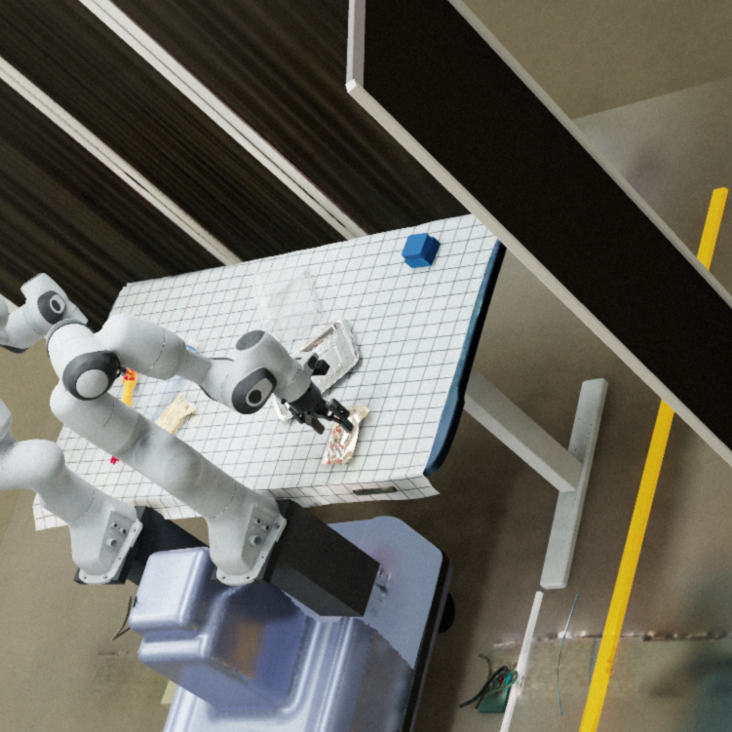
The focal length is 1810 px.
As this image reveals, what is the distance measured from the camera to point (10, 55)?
493.1 centimetres

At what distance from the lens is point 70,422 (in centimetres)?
379.1

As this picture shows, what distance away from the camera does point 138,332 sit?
375.1cm

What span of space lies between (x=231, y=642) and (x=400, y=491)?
56.7 cm

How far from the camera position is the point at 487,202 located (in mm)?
3271

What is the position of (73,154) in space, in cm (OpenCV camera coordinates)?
(-83.8, -60.6, 519.1)

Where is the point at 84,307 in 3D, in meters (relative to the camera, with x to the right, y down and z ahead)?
(-0.843, -0.175, 5.419)

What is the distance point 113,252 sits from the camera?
538.4 cm

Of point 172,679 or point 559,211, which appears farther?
point 172,679

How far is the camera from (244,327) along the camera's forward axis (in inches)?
183.03

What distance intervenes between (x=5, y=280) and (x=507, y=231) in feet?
7.806

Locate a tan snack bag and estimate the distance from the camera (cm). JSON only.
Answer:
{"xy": [173, 422], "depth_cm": 457.9}

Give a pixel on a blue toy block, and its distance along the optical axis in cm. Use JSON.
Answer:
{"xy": [429, 246], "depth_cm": 428.9}

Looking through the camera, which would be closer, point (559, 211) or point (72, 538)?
point (559, 211)

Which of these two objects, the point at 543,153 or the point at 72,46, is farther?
the point at 72,46

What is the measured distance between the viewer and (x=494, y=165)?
11.030ft

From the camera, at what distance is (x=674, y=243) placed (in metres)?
4.009

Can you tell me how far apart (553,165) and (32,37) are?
5.915ft

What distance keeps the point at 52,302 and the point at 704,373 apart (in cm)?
168.7
